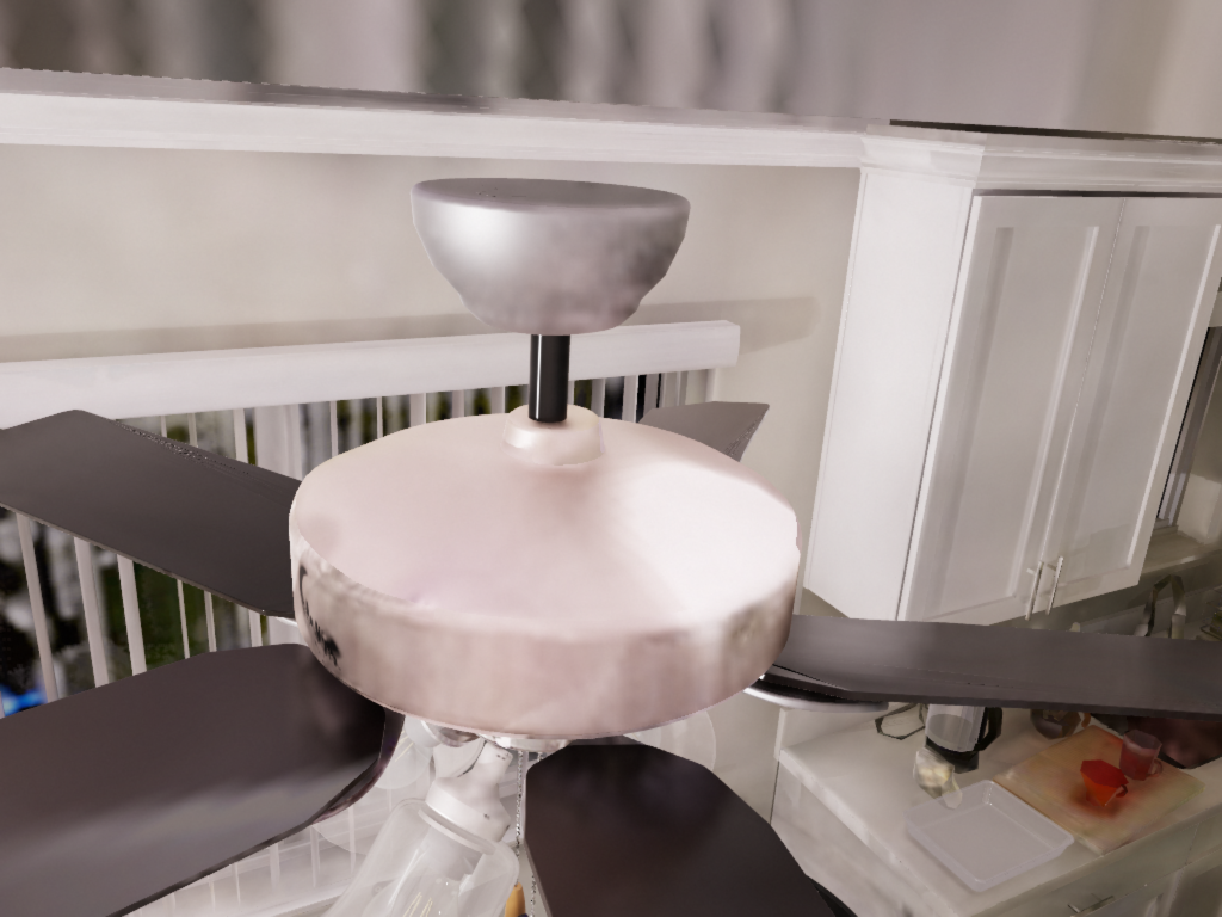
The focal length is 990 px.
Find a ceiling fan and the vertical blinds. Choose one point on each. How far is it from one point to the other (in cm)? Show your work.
Ceiling fan: at (443, 572), depth ≈ 46.1 cm
Vertical blinds: at (102, 382), depth ≈ 149.0 cm
Gap in the image plane ≈ 70.8 cm
Depth gap = 149.0 - 46.1 = 102.9 cm
Distance = √(gap in the image plane² + depth gap²) = √(70.8² + 102.9²) = 124.9 cm
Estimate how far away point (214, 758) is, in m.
0.48
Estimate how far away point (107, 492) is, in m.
0.81
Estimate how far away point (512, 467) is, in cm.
53.9
